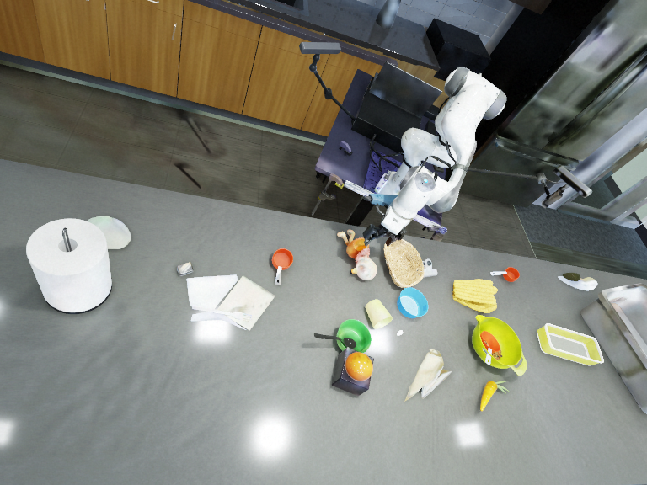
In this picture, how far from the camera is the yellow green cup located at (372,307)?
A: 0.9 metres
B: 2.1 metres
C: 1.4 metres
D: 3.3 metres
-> C: 1.4 metres
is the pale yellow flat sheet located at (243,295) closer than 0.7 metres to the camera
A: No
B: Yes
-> A: No
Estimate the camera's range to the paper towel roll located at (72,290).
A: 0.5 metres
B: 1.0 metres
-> B: 1.0 metres
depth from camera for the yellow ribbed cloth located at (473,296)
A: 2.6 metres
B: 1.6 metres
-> B: 1.6 metres
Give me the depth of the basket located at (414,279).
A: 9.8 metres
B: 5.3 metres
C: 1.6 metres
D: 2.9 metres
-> C: 1.6 metres
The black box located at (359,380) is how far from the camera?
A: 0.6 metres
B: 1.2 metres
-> B: 1.2 metres
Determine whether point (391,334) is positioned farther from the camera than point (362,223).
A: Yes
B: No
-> B: No
